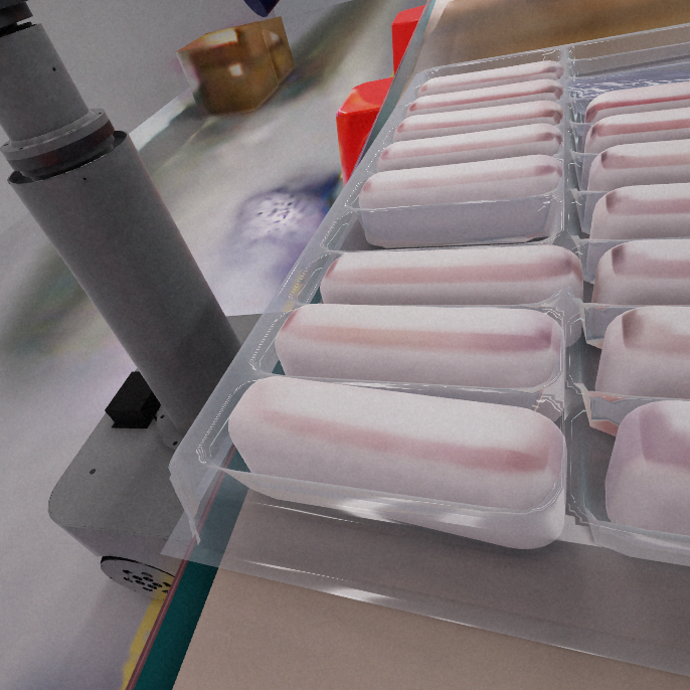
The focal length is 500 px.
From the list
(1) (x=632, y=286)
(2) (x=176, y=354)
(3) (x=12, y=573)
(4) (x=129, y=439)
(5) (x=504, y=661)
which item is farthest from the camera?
(3) (x=12, y=573)

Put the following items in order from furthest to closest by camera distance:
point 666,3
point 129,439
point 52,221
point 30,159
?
point 129,439, point 52,221, point 30,159, point 666,3

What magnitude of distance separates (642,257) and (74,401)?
176.6cm

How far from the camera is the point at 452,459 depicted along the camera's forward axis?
13.3 centimetres

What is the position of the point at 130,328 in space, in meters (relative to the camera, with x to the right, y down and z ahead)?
(-0.320, -0.025, 0.752)

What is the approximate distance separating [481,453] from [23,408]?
74.73 inches

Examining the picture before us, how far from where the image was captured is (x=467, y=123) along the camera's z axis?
31.1cm

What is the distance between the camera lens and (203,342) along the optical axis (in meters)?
0.807

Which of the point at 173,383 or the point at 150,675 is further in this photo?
the point at 173,383

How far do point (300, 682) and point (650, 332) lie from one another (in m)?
0.141

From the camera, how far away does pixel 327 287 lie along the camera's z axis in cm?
21.5

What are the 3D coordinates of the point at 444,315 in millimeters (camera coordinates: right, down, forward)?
(35, -10, 176)

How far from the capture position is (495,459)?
0.423 ft

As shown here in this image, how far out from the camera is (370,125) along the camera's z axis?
5.095 feet

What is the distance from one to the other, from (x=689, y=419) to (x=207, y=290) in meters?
0.766

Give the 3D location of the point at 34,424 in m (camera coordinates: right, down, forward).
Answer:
(-0.978, 0.252, 1.591)

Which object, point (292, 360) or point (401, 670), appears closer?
point (401, 670)

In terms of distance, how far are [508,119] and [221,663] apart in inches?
12.08

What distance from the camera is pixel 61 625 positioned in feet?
3.491

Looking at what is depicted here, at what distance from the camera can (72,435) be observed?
1510 mm

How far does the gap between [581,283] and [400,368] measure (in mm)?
75

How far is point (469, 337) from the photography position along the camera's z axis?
16.5 cm

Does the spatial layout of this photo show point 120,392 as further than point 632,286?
Yes
